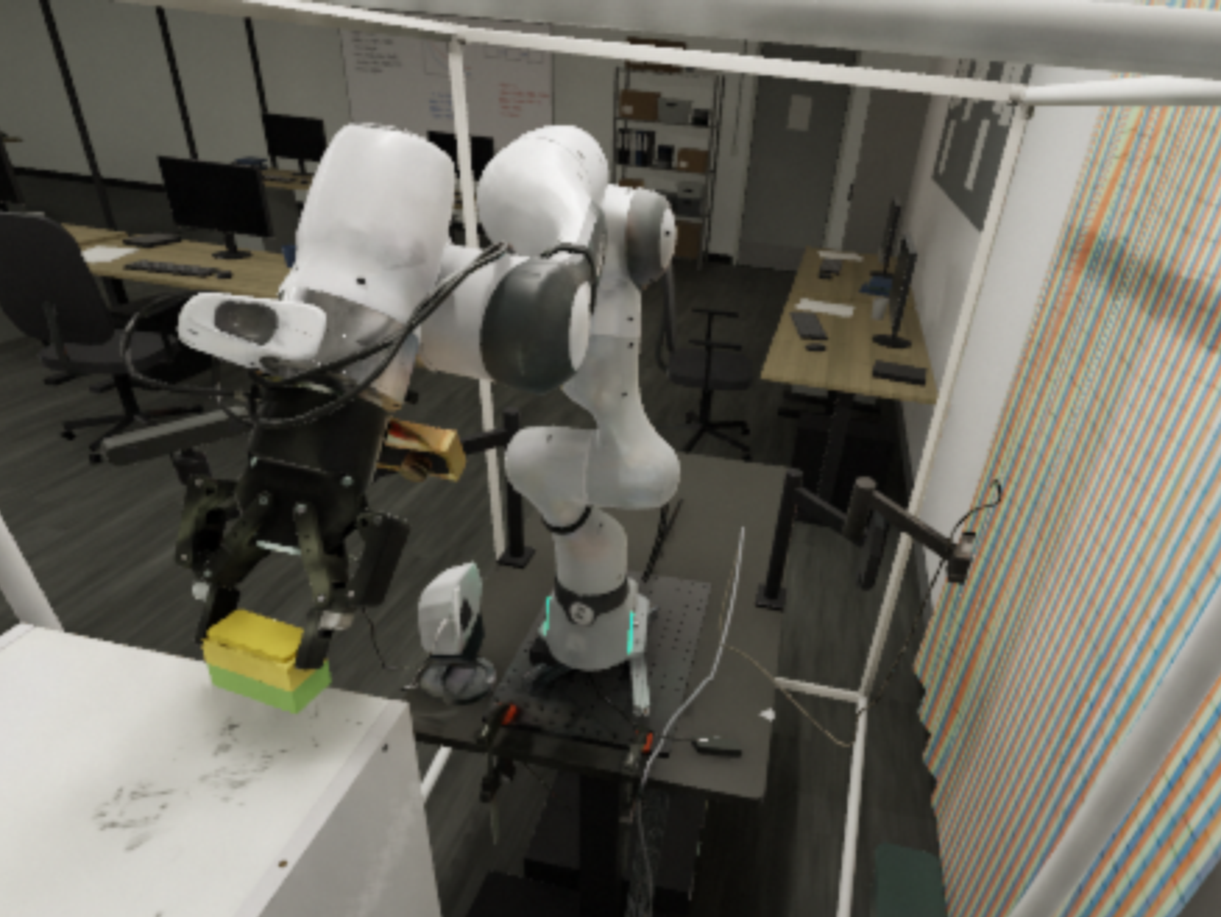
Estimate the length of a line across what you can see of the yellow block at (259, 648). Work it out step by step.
True size ~ 3.6 cm
Edge pixels: (250, 676), (269, 619)
Apparent size = sqrt((269 - 250)**2 + (676 - 619)**2) = 60 px
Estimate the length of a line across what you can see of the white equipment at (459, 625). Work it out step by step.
True size ~ 23.8 cm
Edge pixels: (445, 704), (472, 563)
Apparent size = sqrt((472 - 445)**2 + (704 - 563)**2) = 144 px
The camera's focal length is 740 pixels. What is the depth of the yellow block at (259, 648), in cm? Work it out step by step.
Distance = focal length * true size / apparent size = 740 * 3.6 / 60 = 44.4 cm
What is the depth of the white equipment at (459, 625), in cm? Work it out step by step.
Distance = focal length * true size / apparent size = 740 * 23.8 / 144 = 122.3 cm
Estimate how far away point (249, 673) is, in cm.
45.5
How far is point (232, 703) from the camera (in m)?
0.506
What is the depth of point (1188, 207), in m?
1.187
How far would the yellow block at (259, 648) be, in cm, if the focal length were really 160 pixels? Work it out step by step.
Distance = focal length * true size / apparent size = 160 * 3.6 / 60 = 9.6 cm
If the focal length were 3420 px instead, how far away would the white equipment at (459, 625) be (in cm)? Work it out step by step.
Distance = focal length * true size / apparent size = 3420 * 23.8 / 144 = 565.2 cm
